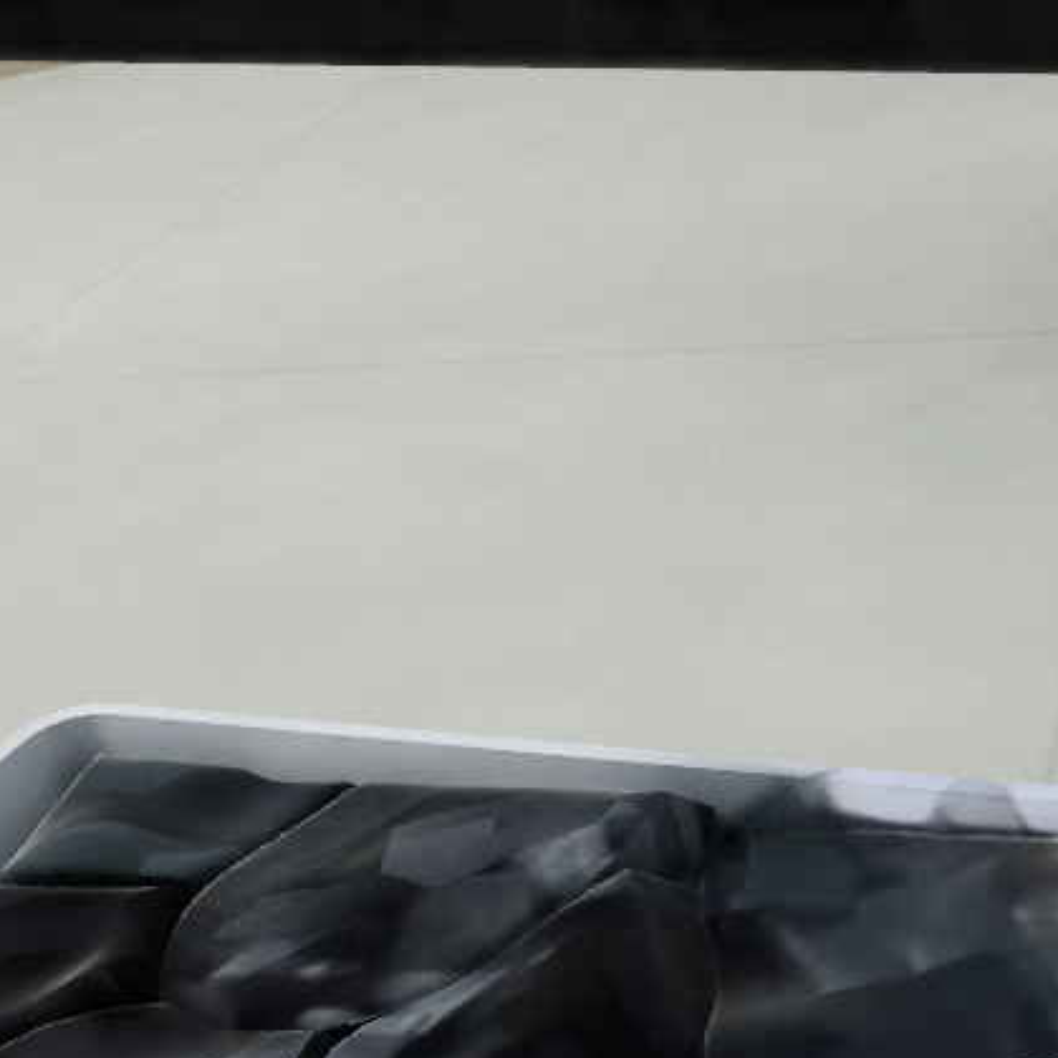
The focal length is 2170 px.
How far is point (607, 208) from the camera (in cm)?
120.5
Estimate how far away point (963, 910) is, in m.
0.478
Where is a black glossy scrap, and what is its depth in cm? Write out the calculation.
Location: (410, 927)
Edge pixels: (161, 1001), (611, 790)
Span in the image = √((611 - 161)² + (1001 - 790)²) = 497 px
Real span ≈ 12.0 cm
Distance from the camera = focal length × real span / span in the image = 2170 × 12.0 / 497 = 52.4 cm
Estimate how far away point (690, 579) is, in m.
0.774
